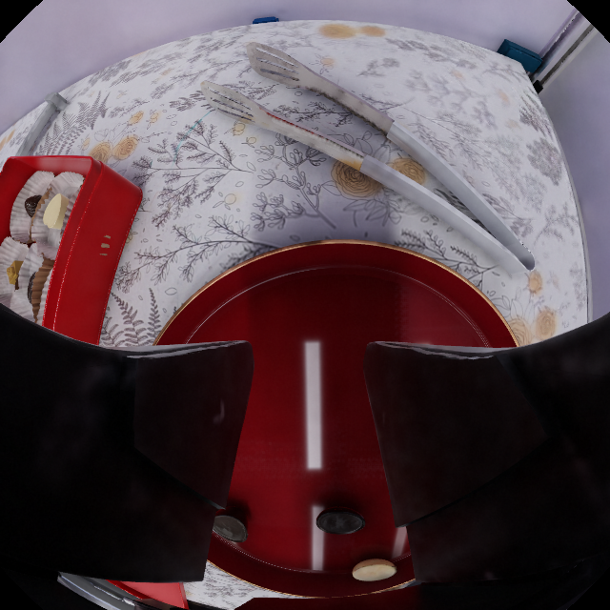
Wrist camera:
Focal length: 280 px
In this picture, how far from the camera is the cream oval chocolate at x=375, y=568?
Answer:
around 6.2in
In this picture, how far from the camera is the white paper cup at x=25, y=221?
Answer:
around 7.7in
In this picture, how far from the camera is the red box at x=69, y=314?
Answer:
around 5.9in
